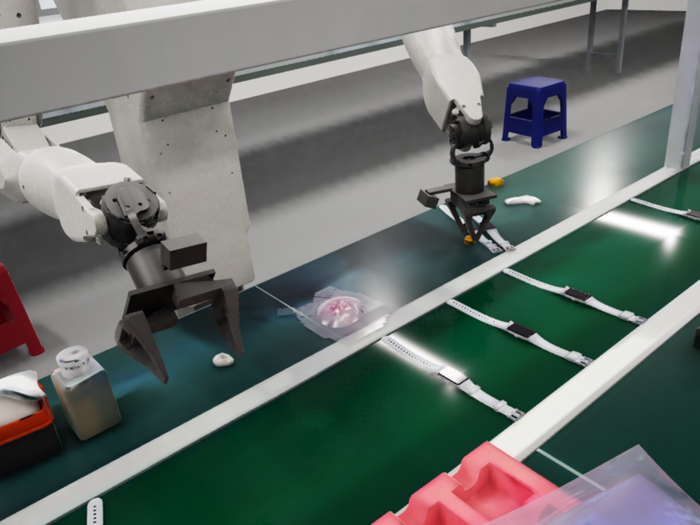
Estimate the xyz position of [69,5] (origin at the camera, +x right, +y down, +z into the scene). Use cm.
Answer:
(-52.1, -47.8, 118.6)

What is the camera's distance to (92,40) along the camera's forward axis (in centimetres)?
36.5

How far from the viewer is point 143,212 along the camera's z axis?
75.5 centimetres

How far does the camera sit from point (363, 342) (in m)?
1.026

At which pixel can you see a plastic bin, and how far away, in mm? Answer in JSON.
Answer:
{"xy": [29, 425], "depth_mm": 826}

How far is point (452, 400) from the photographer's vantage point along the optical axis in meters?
0.890

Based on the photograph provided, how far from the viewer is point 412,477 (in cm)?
77.0

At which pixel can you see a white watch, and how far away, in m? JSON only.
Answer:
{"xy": [476, 394], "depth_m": 0.890}

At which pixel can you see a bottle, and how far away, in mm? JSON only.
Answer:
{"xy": [90, 415], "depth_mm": 869}

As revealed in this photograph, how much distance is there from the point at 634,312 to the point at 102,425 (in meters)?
0.836

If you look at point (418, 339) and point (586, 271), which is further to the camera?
point (586, 271)

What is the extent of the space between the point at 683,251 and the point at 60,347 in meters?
2.311

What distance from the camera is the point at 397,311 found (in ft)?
3.617

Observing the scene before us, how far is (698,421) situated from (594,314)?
0.877 feet

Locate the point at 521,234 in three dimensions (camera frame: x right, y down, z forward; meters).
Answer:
(0.360, -0.059, 1.338)

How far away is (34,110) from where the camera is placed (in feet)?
1.170

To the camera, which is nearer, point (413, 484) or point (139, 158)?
point (413, 484)

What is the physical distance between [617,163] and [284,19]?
143.2 centimetres

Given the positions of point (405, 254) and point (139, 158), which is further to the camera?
point (405, 254)

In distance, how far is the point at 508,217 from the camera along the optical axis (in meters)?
1.421
